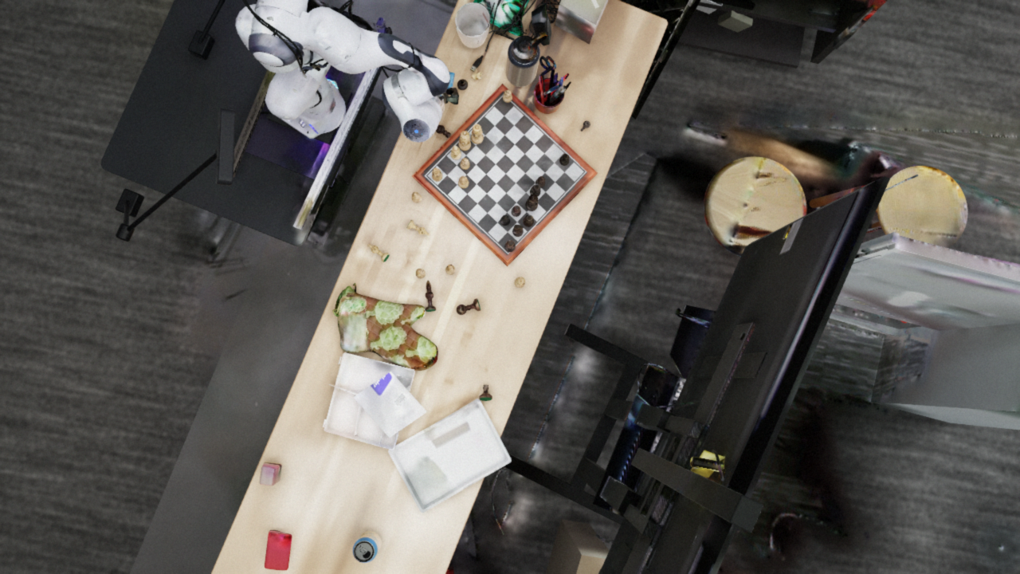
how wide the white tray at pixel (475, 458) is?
0.20 m.

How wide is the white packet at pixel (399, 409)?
0.15 m.

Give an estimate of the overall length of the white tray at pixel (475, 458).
0.29 m.

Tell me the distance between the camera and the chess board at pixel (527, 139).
2.54 m.

